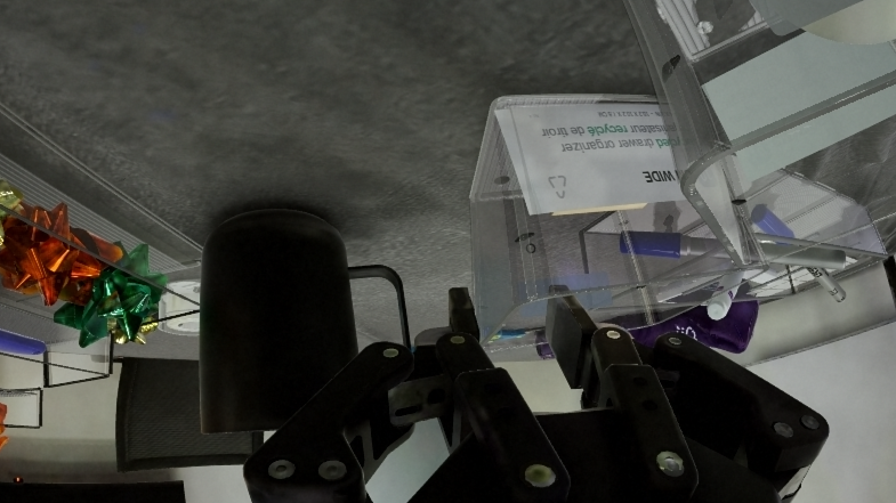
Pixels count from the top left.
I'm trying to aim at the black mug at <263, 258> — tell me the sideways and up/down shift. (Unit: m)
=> 0.103 to the left, then 0.008 up
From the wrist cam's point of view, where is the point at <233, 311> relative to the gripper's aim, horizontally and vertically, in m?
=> 0.114 to the left, then 0.011 down
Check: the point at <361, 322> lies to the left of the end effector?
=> Yep.
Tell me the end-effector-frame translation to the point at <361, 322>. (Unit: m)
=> 0.090 to the left, then 0.145 down, then 0.273 forward
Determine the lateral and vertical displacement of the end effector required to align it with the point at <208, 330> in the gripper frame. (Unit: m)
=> 0.128 to the left, then 0.021 down
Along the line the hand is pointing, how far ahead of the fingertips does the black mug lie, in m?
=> 0.031
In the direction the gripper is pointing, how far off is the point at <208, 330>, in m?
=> 0.016
